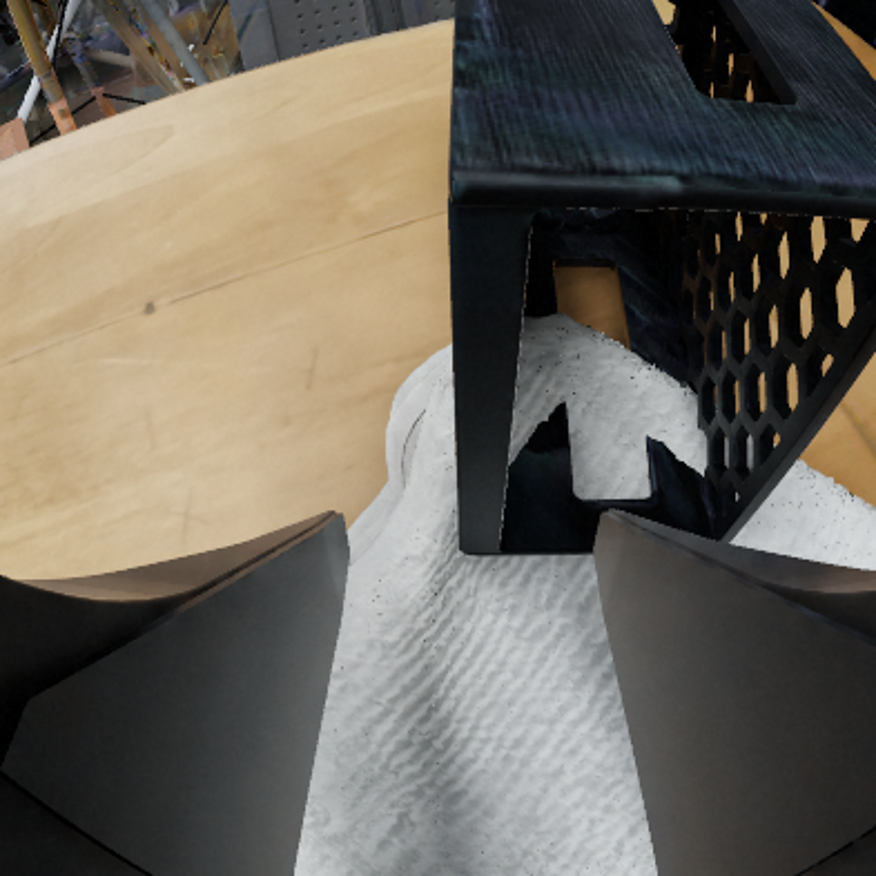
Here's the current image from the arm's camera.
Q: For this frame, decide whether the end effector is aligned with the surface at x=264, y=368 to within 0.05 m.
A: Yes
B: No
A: B
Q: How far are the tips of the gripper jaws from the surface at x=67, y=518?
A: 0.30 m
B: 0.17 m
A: B
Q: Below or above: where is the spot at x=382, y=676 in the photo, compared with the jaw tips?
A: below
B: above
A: A
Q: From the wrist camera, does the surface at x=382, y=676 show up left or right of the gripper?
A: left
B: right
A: A
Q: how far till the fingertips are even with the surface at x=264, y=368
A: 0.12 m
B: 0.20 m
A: A
